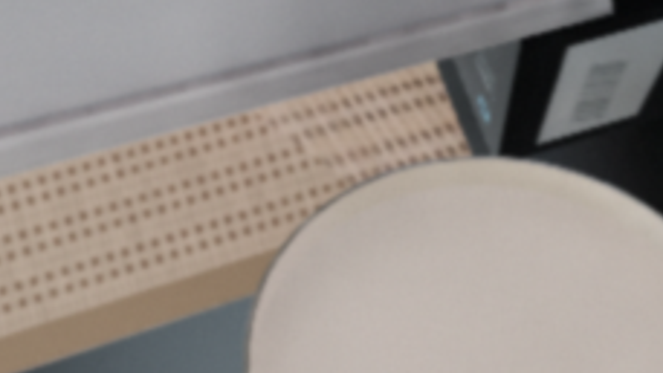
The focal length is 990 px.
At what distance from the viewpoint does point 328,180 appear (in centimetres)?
99.5

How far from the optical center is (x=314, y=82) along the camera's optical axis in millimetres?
302

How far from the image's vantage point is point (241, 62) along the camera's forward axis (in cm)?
28.9

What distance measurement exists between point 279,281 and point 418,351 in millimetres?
18

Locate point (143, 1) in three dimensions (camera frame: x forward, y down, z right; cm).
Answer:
(25.6, -4.6, -4.6)

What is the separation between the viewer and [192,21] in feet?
0.879

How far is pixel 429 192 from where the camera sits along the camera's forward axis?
0.123 meters

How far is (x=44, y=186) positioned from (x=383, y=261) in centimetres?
92.6

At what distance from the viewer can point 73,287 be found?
0.974 metres

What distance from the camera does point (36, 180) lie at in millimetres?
1001

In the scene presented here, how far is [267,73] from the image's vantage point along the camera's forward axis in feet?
0.956

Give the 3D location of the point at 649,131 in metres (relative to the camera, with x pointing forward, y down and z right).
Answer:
(0.467, -0.027, 0.155)

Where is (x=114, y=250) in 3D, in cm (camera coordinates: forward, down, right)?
(98.2, 6.1, -20.4)

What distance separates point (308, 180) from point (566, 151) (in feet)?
1.381

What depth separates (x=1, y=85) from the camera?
271mm
